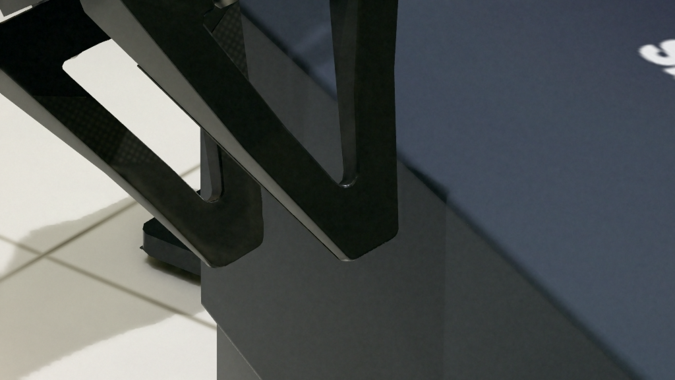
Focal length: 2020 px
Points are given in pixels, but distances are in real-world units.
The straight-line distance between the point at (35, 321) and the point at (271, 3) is 31.4 centimeters.
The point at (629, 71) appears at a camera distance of 52.0 centimeters.
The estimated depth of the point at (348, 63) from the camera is 41.1 centimeters.
